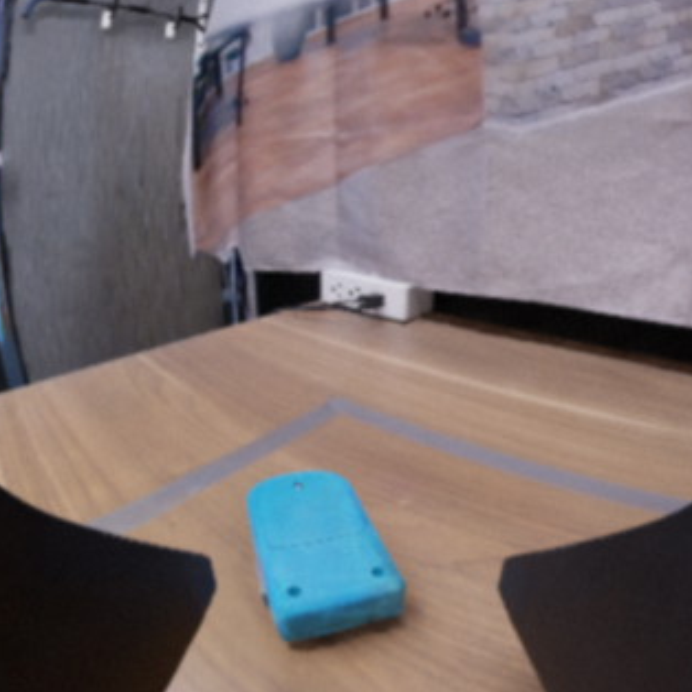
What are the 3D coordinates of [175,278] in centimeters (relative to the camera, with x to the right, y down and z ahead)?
(-70.1, -25.9, 160.0)

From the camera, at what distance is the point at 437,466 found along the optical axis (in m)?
0.250

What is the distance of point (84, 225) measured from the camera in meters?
1.245

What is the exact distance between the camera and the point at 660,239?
12.08 inches

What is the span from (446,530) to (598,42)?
1.455 ft

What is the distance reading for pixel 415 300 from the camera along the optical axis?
1.659 feet

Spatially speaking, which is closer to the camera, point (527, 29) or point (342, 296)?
point (527, 29)

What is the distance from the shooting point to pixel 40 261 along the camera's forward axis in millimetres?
1152

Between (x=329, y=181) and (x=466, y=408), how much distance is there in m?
0.378

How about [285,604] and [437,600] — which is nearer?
[285,604]

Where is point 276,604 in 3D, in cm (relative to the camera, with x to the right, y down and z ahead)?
(-2.4, 9.1, 12.6)

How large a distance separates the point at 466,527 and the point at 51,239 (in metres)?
1.509

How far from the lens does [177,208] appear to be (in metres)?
1.516

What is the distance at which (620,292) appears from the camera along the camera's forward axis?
34.6 centimetres

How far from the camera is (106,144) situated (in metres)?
1.206

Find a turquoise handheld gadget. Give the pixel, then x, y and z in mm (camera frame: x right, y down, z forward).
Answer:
(351, 574), at (1, 84, 139)

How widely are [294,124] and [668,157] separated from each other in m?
0.485

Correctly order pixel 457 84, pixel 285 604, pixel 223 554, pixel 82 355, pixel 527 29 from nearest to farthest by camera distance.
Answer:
1. pixel 285 604
2. pixel 223 554
3. pixel 527 29
4. pixel 457 84
5. pixel 82 355
